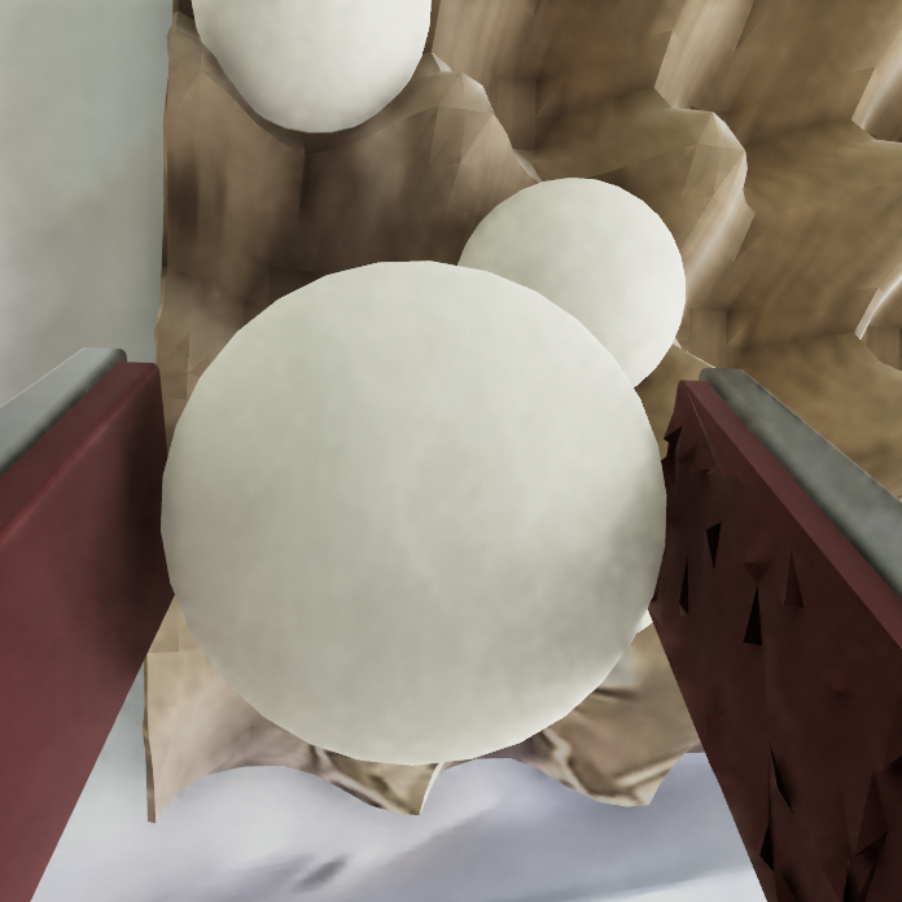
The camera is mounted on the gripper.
The real-world width of the egg near [384, 594] is close to 3.6cm.
